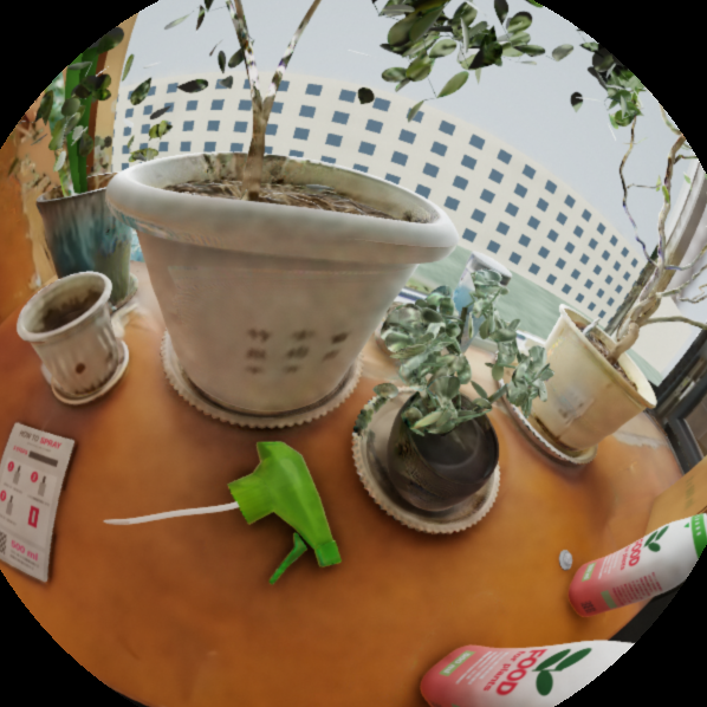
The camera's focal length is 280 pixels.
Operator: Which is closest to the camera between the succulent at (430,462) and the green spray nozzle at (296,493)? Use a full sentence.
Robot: Depth-wise, of the succulent at (430,462) and the green spray nozzle at (296,493), the nearer is the green spray nozzle.
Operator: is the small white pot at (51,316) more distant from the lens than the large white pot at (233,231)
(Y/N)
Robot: Y
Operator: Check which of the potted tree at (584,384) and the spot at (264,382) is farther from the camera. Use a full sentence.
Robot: Looking at the potted tree at (584,384) and the spot at (264,382), the one further back is the potted tree at (584,384).
